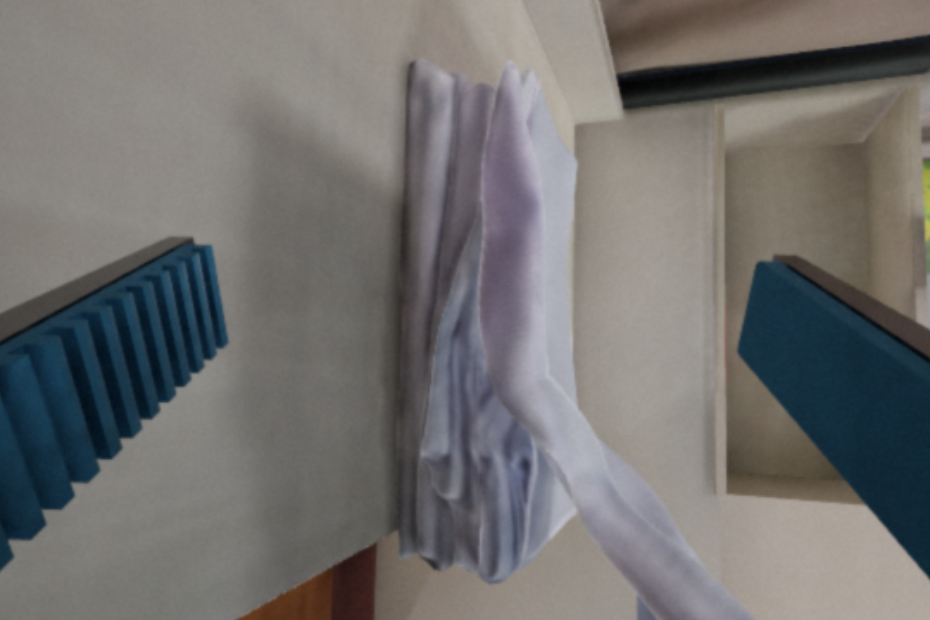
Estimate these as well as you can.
**Question:** Looking down from my wrist, is the pale cloth at [590, 475] off to my left? Format: JSON
**Answer:** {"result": false}

**Question:** how far do the fingers have to go forward to get to the pale cloth at [590, 475]
Give it in cm. Format: JSON
**Answer:** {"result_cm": 7.6}

**Question:** How far left or right should I steer the arm to line up with point [176, 480], in cm? Format: JSON Count right as positive.
**Answer:** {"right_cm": -13.1}

**Question:** Operator here: in the gripper camera, should I jog up or down to aim at the pale cloth at [590, 475]? Format: JSON
**Answer:** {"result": "down"}

**Question:** Is point [678, 594] sitting left or right of the fingertips? Format: JSON
**Answer:** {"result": "right"}

**Question:** what sideways move puts the gripper in line with point [335, 140], in cm? Format: JSON Count right as positive.
**Answer:** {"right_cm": -9.7}

**Question:** How far forward of the tool tip is point [335, 140], along the tool axis, in cm? Format: JSON
**Answer:** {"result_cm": 28.0}

